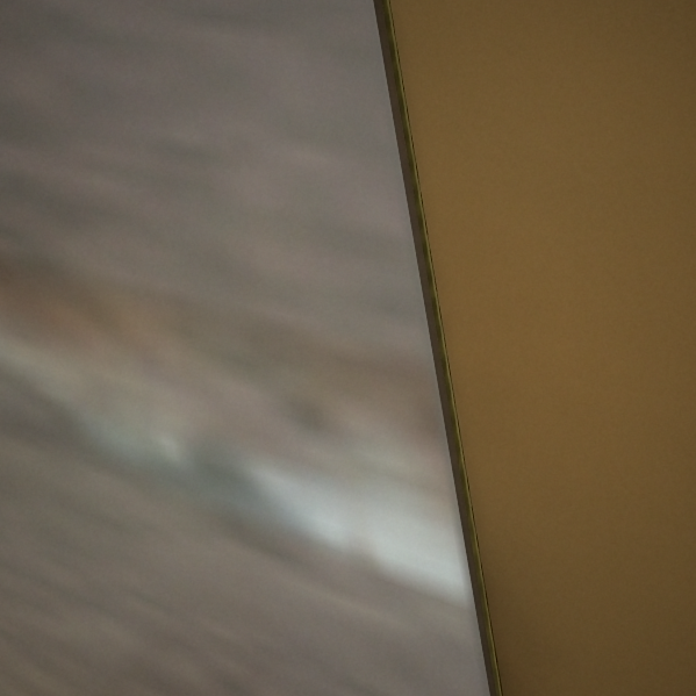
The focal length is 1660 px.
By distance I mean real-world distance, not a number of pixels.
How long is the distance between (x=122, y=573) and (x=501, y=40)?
55.0 cm

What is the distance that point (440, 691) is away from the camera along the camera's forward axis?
94.6 centimetres

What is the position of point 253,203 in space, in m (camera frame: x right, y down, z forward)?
(-0.048, -0.073, 0.847)

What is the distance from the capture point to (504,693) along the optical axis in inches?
36.29

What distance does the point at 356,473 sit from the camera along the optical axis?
0.900 metres

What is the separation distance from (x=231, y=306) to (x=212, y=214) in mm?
55

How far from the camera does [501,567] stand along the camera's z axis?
0.871m

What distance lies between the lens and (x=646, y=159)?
683mm

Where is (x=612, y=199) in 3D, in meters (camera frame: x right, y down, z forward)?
(0.112, -0.063, 0.705)

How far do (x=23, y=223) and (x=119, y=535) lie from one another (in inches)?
9.00

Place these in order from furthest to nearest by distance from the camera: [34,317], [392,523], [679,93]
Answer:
[34,317]
[392,523]
[679,93]

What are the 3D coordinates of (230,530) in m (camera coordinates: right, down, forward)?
(-0.071, 0.111, 1.009)

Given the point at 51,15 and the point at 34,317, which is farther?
the point at 34,317

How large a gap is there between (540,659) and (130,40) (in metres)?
0.390

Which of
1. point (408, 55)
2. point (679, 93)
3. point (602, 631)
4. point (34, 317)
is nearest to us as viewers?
point (679, 93)

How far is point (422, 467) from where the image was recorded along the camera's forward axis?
0.860 metres

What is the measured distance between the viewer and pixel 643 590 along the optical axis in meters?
0.809

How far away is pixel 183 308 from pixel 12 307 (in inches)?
6.65

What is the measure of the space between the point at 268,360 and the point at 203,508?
0.153m

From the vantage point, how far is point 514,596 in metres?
0.876

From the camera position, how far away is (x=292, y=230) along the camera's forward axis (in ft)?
2.747

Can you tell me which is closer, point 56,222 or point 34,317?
point 56,222

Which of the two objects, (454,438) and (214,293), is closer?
(454,438)
